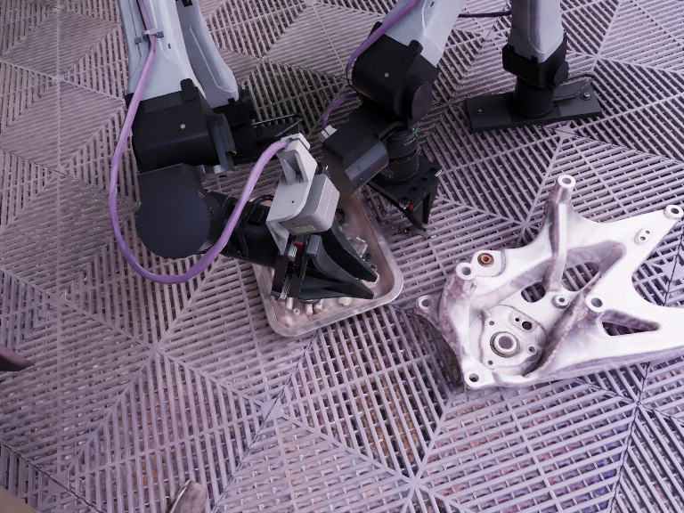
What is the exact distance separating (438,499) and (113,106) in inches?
36.49

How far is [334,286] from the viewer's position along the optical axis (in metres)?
0.534

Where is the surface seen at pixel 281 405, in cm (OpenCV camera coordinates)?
(-7.7, 19.2, 69.2)

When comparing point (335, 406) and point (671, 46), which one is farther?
point (671, 46)

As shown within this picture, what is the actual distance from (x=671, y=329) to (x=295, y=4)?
0.978 m

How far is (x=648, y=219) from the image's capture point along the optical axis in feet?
2.391

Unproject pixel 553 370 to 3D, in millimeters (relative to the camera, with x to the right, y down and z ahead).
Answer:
(238, 128, 606)

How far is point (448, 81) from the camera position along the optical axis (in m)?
0.975

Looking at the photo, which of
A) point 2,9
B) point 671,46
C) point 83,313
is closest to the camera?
point 83,313

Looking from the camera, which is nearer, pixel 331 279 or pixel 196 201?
pixel 196 201

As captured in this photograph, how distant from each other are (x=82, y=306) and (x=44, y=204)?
0.838 feet

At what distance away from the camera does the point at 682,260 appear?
28.61 inches

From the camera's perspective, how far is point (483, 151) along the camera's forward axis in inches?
34.71

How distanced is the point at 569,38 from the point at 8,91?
3.761 feet

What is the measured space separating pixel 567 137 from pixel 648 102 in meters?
0.155

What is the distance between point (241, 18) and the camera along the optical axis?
1.170 metres

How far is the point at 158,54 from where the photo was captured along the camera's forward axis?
491mm

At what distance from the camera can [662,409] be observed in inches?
24.71

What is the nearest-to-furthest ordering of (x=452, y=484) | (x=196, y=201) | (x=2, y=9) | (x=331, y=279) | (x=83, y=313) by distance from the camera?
(x=196, y=201) → (x=331, y=279) → (x=452, y=484) → (x=83, y=313) → (x=2, y=9)

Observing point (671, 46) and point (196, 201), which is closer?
point (196, 201)

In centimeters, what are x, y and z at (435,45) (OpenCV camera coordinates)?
(9.8, -22.1, 56.4)

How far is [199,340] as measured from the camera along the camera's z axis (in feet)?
2.531

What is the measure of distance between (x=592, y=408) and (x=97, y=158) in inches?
35.59
